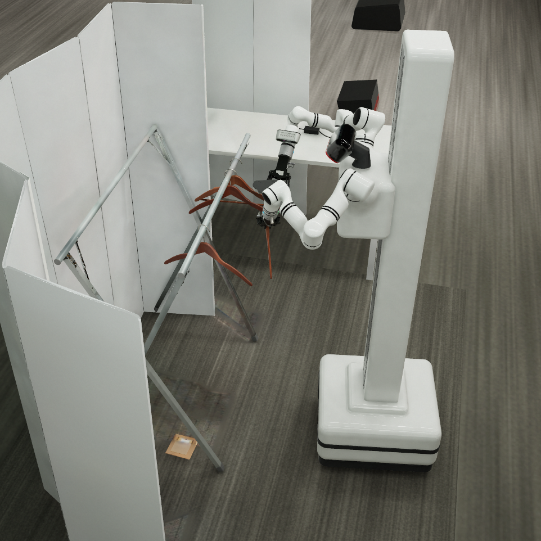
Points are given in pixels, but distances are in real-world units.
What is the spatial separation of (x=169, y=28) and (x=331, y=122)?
0.88 metres

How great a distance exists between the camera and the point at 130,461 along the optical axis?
2135 millimetres

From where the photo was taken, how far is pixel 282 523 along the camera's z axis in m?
3.42

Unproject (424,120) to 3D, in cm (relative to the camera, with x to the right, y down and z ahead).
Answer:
(52.8, -51.4, 264.1)

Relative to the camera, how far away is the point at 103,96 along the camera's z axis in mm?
3440

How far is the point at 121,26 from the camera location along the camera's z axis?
11.368 feet

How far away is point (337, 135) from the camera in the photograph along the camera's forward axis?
2.81 meters

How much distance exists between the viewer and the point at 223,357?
4.23m

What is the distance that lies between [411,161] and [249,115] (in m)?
2.17

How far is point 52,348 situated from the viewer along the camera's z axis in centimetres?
200.1

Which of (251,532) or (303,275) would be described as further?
(303,275)

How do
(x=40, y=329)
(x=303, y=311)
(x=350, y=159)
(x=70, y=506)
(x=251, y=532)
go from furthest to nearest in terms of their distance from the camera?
(x=303, y=311), (x=251, y=532), (x=350, y=159), (x=70, y=506), (x=40, y=329)

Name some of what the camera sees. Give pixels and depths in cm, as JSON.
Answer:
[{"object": "brown wooden hanger", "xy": [209, 250], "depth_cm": 310.9}, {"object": "metal clothes rack", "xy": [82, 227], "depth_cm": 302.9}]

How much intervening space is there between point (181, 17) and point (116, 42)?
0.33 meters

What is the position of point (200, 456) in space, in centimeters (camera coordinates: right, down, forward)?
(-33.4, 88.7, 370.0)

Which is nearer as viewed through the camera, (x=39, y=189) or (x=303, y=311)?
(x=39, y=189)

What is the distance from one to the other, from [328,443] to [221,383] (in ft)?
2.63

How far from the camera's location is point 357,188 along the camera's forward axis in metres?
2.64
